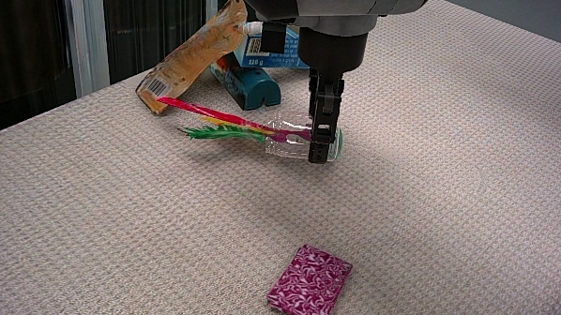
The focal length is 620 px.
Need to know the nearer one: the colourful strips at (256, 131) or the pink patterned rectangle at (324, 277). The pink patterned rectangle is closer.
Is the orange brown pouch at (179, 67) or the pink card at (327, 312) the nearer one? The pink card is in front.
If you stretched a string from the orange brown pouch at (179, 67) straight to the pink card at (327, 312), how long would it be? Estimated: 0.408 m.
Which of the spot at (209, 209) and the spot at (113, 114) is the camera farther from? The spot at (113, 114) is further.
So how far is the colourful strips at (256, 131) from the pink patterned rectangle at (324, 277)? Estimated: 0.222 m.
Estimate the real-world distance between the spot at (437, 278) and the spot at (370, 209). I get 0.116 m.
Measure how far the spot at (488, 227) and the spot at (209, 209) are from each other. Close to 0.321 m.
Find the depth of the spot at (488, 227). Somewhere near 0.714 m.
